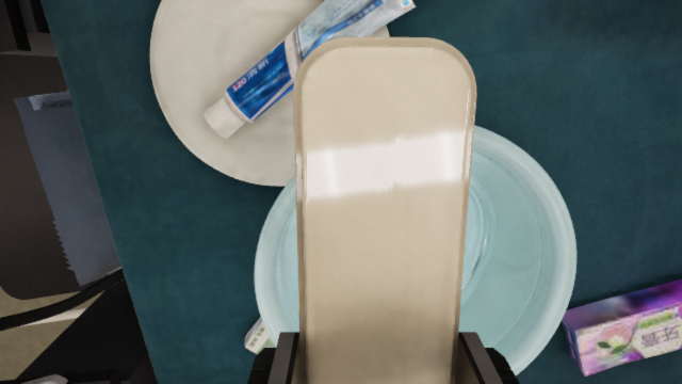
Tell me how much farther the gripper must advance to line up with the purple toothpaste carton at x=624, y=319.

25.6 centimeters

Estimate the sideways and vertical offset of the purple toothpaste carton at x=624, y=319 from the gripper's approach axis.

right: 26.6 centimeters, then down: 14.1 centimeters

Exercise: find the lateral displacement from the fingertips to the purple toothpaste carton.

right: 26.6 centimeters

